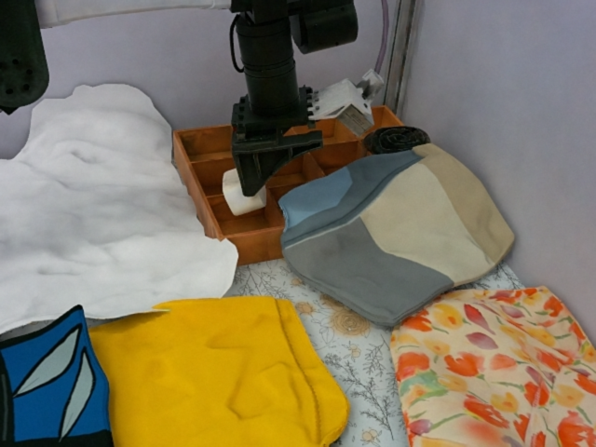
Seen from the camera, point (105, 65) lies at a depth of 100.5 cm.
Between point (339, 202) and point (289, 243), the distance is 8.7 cm.
From the camera's viewpoint, the farther of point (68, 355) and point (339, 202) is point (339, 202).
From where the picture was taken, point (291, 176) is about 103.3 cm away.
The range from the camera to point (289, 243) is 85.7 cm.
